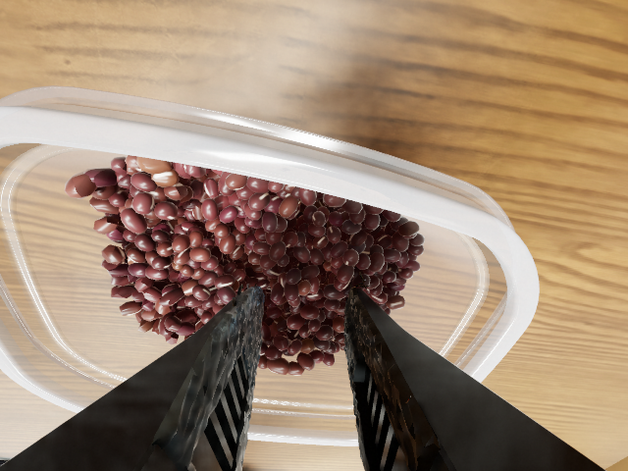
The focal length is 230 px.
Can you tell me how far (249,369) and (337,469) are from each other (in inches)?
13.29

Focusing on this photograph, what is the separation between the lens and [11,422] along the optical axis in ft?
0.78

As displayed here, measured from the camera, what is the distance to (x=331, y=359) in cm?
11.7

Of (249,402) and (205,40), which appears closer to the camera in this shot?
(249,402)

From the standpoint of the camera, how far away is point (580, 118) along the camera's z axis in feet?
0.36

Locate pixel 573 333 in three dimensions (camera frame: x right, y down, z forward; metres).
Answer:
(0.200, 0.075, 0.180)

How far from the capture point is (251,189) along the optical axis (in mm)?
79

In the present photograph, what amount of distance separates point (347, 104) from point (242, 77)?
0.157ft

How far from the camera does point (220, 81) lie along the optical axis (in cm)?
10.3

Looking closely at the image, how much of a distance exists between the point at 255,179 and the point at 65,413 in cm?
33.4

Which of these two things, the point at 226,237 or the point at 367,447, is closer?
the point at 367,447

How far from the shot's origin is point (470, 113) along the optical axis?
0.11 metres

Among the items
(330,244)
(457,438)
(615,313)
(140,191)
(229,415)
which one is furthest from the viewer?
(615,313)

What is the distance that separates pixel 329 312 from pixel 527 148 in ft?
0.42

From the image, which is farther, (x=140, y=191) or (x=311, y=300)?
(x=311, y=300)

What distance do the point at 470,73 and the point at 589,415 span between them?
35.7 cm

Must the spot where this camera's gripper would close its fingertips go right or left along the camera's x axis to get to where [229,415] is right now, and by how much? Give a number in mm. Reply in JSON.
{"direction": "left", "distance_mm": 18}

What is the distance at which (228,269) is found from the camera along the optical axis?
110mm

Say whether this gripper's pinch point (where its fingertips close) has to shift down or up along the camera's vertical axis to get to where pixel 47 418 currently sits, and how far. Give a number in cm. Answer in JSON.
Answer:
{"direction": "down", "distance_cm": 15.7}

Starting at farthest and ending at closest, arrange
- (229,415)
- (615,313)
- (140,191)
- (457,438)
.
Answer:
(615,313)
(140,191)
(229,415)
(457,438)

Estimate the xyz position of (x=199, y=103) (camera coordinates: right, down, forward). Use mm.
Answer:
(-52, -60, 107)

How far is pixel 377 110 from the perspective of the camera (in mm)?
109

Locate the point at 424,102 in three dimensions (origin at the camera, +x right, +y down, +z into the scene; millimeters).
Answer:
(51, -61, 107)

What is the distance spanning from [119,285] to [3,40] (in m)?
0.11

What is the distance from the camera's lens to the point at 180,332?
0.11 metres

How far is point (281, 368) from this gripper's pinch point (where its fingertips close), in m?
0.04

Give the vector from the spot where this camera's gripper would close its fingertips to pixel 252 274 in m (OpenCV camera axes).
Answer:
(-0.028, -0.006, 0.025)
